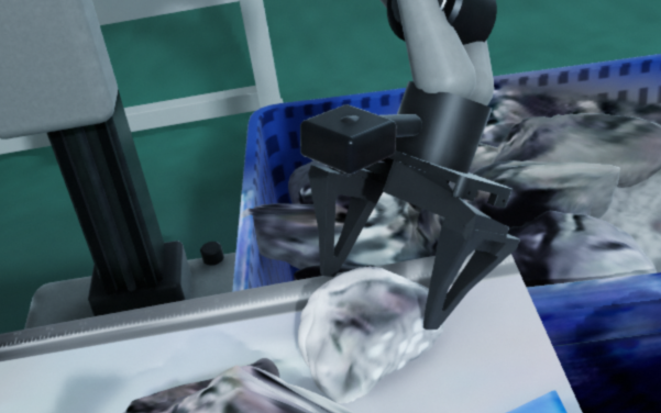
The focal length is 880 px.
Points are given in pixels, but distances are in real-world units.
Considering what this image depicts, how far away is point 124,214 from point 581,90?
27.27 inches

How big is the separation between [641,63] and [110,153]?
74.1cm

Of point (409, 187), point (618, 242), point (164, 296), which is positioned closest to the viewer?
point (409, 187)

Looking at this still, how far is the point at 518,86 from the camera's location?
1142 millimetres

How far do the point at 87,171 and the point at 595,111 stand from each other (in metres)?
0.734

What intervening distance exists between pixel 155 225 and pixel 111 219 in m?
0.124

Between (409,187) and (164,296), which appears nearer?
(409,187)

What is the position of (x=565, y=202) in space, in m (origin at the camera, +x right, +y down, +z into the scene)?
(0.236, -0.004, 0.900)

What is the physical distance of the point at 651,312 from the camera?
32.96 inches

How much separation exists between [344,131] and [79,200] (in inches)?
36.25

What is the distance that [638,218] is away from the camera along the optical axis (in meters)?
1.003

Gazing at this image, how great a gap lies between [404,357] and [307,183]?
0.546 meters

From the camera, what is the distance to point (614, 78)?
1.140 meters

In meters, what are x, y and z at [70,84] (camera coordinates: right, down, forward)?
(-0.328, -0.155, 1.094)

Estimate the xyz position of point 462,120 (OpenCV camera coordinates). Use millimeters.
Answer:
(82, -54, 556)

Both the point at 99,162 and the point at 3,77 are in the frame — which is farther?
the point at 99,162

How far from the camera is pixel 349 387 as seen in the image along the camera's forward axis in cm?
56.3

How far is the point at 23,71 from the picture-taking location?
1.077 meters

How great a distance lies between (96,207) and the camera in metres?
1.358

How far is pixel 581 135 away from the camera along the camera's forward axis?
102.6 cm

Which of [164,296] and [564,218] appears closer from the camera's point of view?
[564,218]

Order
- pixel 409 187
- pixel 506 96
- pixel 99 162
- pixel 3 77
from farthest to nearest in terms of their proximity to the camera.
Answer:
pixel 99 162 > pixel 506 96 > pixel 3 77 > pixel 409 187

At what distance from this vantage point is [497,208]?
0.910m
